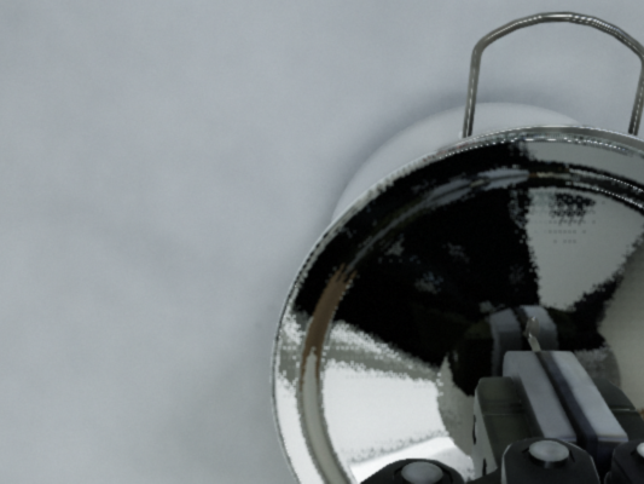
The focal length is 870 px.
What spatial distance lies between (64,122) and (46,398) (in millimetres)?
80

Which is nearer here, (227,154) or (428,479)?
(428,479)

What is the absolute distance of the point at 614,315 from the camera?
0.164m

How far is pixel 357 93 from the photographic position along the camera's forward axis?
0.731 feet

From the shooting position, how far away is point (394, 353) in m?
0.168

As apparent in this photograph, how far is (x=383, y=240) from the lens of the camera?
0.164 metres

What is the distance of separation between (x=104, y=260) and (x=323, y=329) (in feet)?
0.302

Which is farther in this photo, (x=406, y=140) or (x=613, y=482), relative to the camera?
(x=406, y=140)

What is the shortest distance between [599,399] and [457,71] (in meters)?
0.107

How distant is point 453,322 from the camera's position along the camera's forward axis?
0.165 meters

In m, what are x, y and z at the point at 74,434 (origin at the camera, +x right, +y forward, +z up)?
(-0.072, 0.253, -0.056)

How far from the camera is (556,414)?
13.4cm

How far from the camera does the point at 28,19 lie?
22.1cm

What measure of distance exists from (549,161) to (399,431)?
0.060 m

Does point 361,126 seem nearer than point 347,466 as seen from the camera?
No

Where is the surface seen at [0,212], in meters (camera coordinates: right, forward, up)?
(-0.087, 0.235, 0.008)

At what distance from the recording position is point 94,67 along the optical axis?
0.734 feet
